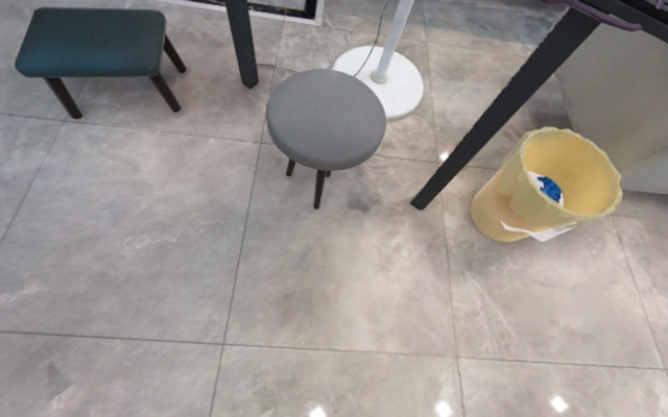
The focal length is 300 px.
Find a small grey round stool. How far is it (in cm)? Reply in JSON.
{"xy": [347, 118], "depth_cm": 68.5}
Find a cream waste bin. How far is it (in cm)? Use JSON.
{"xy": [515, 195], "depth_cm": 73.0}
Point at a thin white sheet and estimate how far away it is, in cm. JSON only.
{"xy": [542, 235], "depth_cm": 82.0}
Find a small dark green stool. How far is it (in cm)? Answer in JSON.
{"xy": [114, 32], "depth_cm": 84.9}
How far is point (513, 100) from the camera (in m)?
0.527
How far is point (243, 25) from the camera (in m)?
0.864
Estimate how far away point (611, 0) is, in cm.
35.5
